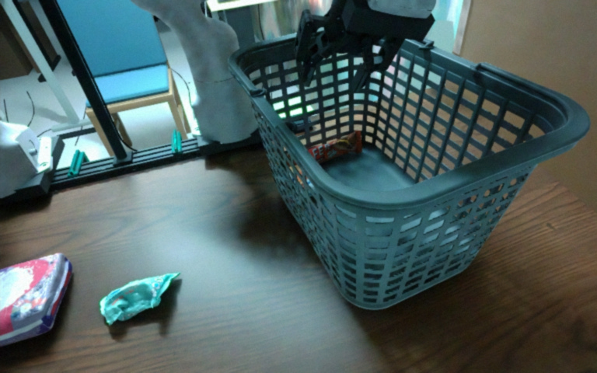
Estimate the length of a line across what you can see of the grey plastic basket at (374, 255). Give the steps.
Real span ≈ 36.1 cm
Opposite edges: (280, 195), (518, 76)
Span in pixels = √((518 - 280)² + (195 - 76)²) = 266 px
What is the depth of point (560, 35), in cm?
61.3
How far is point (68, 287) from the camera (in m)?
0.58
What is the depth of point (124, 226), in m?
0.68
